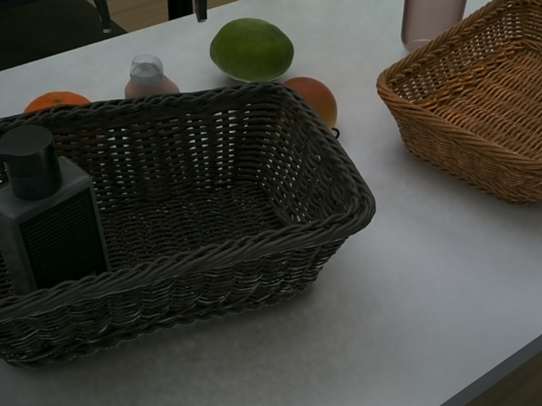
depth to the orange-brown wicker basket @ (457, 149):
69.7 cm.
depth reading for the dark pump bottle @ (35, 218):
51.0 cm.
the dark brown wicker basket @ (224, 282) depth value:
54.7 cm.
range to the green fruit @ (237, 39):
80.4 cm.
